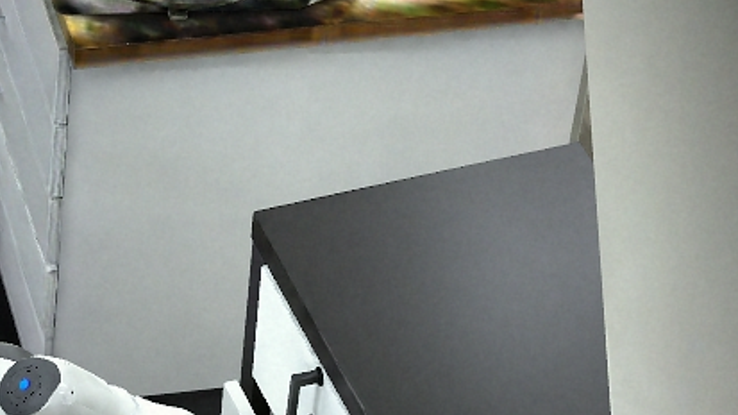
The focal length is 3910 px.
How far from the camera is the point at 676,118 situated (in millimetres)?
3135

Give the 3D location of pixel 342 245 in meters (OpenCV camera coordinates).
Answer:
(-0.028, 0.041, 4.148)

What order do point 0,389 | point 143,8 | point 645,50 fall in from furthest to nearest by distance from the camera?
point 143,8 > point 0,389 > point 645,50

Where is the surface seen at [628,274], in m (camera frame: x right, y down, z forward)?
(0.217, 0.056, 3.286)

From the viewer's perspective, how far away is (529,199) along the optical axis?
422.7 centimetres

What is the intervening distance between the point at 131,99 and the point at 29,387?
1.69 meters

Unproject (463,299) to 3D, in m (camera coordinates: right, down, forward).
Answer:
(0.099, 0.096, 4.100)

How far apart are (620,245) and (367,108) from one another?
8.316 ft

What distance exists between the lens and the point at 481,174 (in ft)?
13.95

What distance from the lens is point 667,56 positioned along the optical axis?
3.14 metres

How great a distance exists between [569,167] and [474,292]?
0.24 m

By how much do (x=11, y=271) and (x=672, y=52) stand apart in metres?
3.17

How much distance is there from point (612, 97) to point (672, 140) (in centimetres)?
14.7

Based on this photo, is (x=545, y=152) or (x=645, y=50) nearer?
(x=645, y=50)

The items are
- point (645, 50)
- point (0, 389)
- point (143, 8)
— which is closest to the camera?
point (645, 50)

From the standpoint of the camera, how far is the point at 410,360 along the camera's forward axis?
4.03 metres

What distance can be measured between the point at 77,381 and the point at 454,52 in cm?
184.1

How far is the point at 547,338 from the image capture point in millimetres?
4066

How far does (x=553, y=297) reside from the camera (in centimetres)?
411.4

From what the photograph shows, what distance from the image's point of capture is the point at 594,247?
164.49 inches

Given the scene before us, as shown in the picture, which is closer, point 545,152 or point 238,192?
point 545,152

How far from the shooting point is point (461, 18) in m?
5.70

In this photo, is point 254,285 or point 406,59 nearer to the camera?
point 254,285
